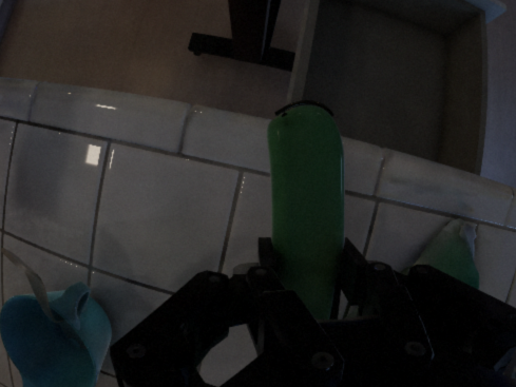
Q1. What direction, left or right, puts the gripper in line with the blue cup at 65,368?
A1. left

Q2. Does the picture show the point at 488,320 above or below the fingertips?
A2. below

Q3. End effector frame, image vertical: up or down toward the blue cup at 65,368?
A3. down

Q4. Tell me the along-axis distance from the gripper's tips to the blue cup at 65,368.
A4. 18 millimeters

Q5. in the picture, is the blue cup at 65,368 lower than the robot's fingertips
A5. yes

